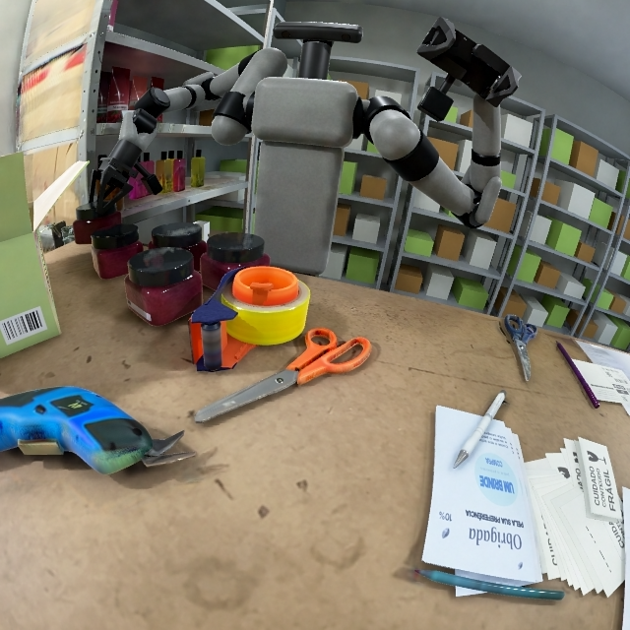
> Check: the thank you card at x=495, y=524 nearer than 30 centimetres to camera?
Yes.
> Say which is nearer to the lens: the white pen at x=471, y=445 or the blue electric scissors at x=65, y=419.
The blue electric scissors.
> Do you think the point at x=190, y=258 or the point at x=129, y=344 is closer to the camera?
The point at x=129, y=344.
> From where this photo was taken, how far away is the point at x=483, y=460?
22.3 centimetres.
